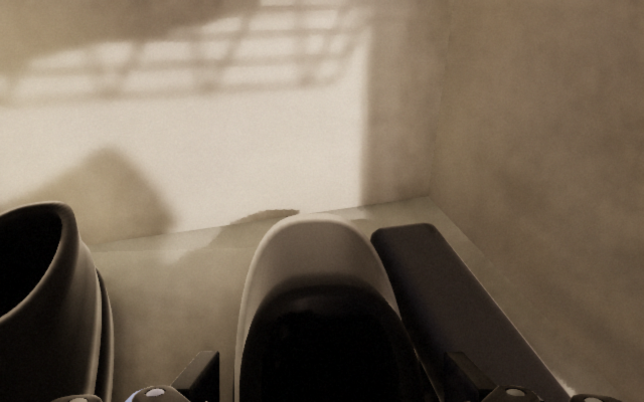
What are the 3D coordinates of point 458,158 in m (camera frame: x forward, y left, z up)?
(0.336, -0.109, 0.034)

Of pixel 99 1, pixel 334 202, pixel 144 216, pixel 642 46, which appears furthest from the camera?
pixel 334 202

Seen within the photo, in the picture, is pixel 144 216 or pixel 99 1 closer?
pixel 99 1

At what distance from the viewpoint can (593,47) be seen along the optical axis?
8.07 inches

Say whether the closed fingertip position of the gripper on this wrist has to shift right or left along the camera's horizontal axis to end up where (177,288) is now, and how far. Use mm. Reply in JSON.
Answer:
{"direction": "left", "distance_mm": 103}

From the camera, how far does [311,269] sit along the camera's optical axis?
0.693 feet

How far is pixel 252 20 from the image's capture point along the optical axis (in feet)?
0.935

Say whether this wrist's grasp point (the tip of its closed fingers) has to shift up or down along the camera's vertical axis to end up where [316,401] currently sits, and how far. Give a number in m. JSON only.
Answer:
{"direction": "down", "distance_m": 0.020}

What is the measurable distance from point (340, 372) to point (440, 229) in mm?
185

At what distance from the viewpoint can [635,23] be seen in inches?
7.21

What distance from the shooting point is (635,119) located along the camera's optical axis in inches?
7.45

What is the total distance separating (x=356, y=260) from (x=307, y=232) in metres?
0.046

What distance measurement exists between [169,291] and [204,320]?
0.040m

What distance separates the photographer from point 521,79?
0.255 metres

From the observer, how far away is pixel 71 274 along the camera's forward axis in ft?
0.682

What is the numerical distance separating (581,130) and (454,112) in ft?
0.403

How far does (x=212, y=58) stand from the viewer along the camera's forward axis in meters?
0.290

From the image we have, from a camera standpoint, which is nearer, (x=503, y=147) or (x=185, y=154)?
(x=503, y=147)

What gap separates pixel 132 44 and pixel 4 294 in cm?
17.0

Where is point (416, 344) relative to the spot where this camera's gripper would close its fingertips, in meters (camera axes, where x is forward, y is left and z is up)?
(0.055, -0.047, -0.010)

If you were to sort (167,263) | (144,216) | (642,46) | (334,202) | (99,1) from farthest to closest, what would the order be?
(334,202) → (144,216) → (167,263) → (99,1) → (642,46)

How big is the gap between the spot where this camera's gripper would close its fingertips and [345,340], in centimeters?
2.2

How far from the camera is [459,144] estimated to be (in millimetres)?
332

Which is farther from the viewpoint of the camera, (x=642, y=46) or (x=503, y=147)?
(x=503, y=147)

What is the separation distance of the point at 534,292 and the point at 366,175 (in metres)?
0.161

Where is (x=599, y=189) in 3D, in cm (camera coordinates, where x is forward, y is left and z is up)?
(21.3, -14.0, 0.6)

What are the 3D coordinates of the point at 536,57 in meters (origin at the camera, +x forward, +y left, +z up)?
(0.241, -0.123, 0.082)
